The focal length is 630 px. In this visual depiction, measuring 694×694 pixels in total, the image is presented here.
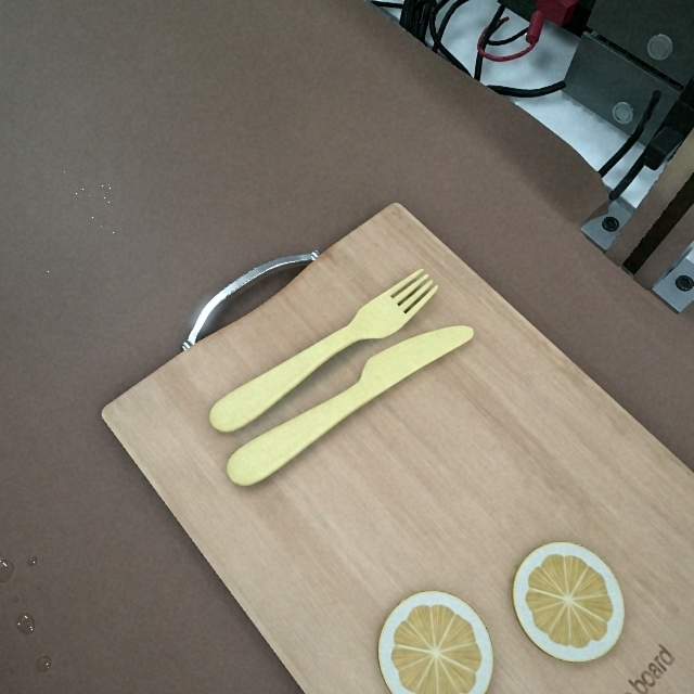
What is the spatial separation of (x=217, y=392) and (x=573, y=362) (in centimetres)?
21.9

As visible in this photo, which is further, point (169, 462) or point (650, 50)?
point (650, 50)

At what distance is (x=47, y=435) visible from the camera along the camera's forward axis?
1.241 feet

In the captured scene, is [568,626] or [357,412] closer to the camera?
[568,626]

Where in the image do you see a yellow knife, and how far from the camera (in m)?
(248,464), 0.350 m

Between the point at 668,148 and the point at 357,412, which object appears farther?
the point at 668,148

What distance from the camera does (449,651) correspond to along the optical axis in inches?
12.43

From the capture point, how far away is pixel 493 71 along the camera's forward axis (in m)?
0.526

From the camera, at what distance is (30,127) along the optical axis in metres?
0.479

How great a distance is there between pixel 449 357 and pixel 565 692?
18.8 centimetres

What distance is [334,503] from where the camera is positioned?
1.144 ft

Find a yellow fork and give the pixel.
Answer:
[253,401]

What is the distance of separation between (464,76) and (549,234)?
0.528 ft

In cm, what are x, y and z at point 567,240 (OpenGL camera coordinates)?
(15.7, 7.6, -44.4)

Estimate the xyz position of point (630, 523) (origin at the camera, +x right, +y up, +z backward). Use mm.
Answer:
(157, -98, -347)

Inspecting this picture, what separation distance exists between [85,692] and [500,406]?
0.895 feet

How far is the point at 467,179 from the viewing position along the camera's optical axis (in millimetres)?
467

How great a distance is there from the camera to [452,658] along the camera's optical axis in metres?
0.314

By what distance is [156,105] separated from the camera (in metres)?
0.491
